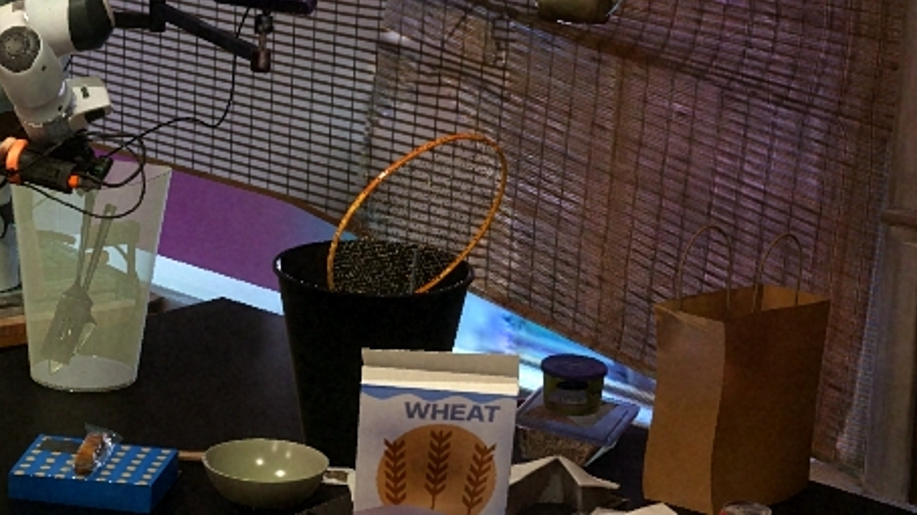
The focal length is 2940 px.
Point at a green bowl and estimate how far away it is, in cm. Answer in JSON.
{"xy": [273, 465], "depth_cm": 394.2}
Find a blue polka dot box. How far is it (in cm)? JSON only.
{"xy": [43, 479], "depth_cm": 385.2}
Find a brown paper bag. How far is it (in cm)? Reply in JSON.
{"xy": [744, 398], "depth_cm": 386.8}
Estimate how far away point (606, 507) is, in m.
3.831
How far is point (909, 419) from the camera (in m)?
4.566
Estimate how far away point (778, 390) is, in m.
3.910
